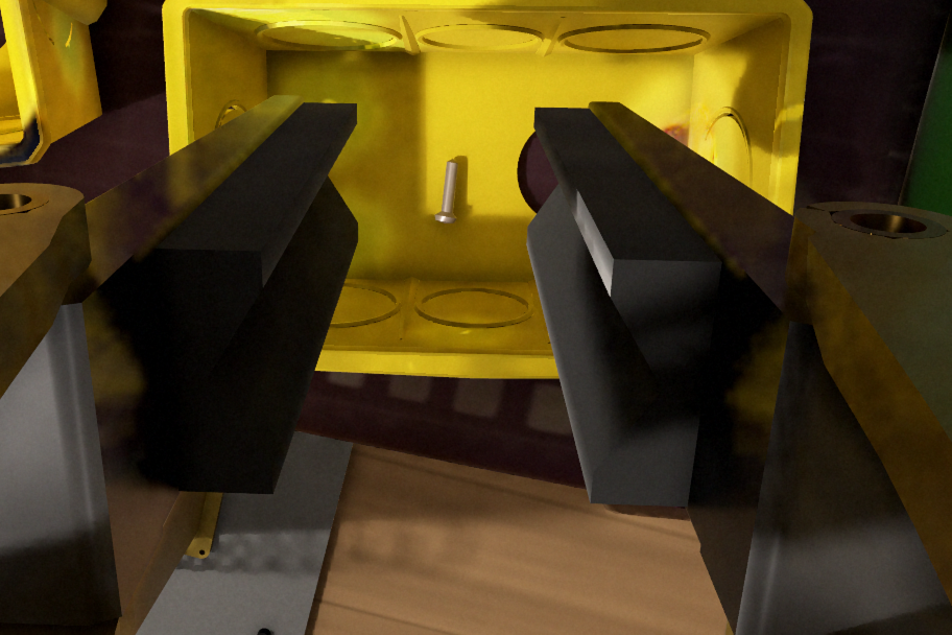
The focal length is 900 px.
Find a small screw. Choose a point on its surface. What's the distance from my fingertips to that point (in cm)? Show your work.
Where the fingertips would meet: pixel (443, 177), depth ≈ 12.9 cm
Small screw: pixel (451, 177), depth ≈ 19.1 cm
Forward = object depth − fingertip depth = 19.1 − 12.9 = 6.2 cm
Right of the fingertips ≈ 0.3 cm
Down from the fingertips ≈ -0.9 cm
Straight-line distance = √(forward² + right² + down²) = √(6.2² + 0.3² + (-0.9)²) = 6.3 cm
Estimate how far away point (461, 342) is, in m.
0.163
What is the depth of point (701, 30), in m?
0.160
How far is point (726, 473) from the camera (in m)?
0.061
